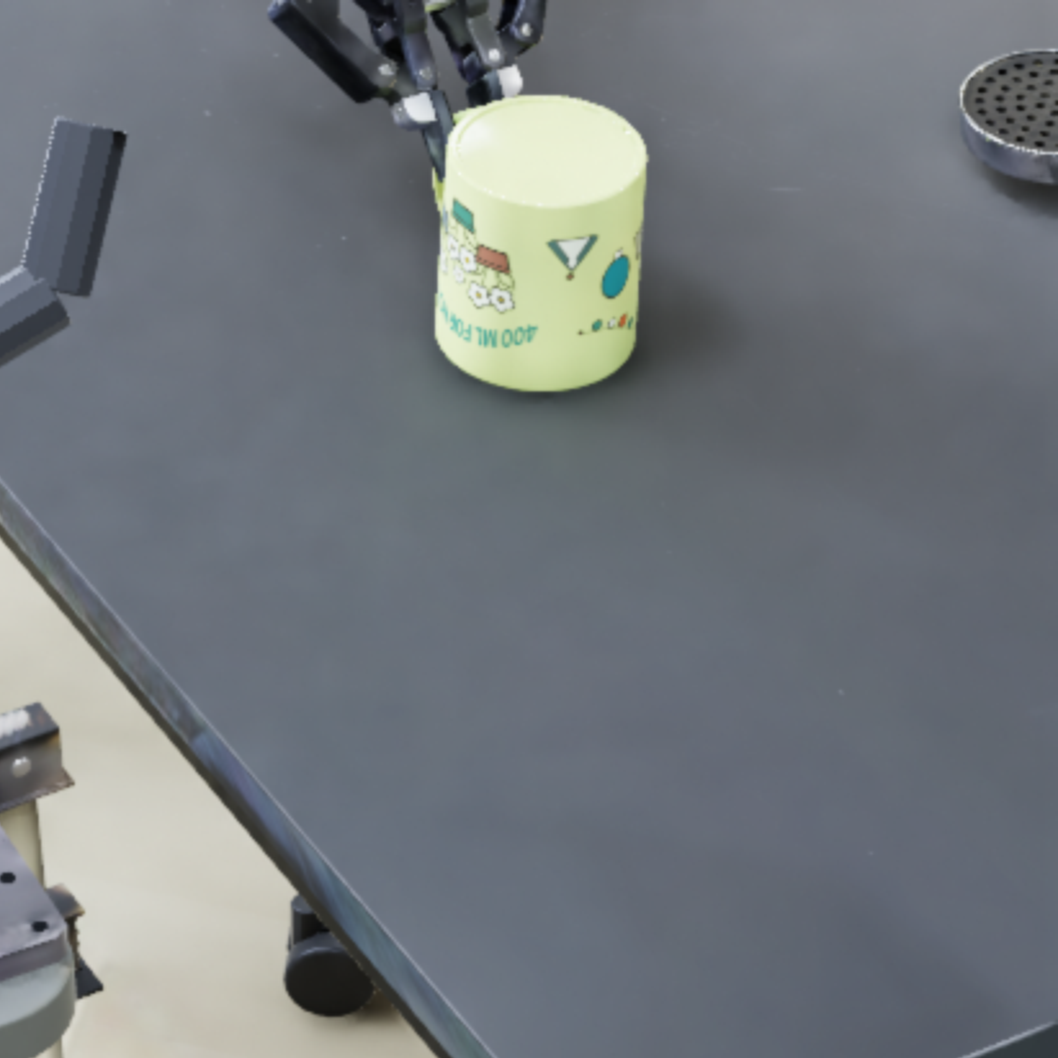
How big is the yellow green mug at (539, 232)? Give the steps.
Actual size ≈ 12.5 cm
Endpoints: (539, 95), (539, 390)
Apparent size = 390 - 95 = 295 px
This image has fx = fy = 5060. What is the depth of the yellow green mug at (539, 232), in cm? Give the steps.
Depth = focal length · actual size / apparent size = 5060 · 12.5 / 295 = 214.4 cm
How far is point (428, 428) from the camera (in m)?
2.130
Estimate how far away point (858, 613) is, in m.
2.026
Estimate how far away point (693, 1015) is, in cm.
184.0
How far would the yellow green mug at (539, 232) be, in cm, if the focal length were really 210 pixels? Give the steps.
Depth = focal length · actual size / apparent size = 210 · 12.5 / 295 = 8.9 cm
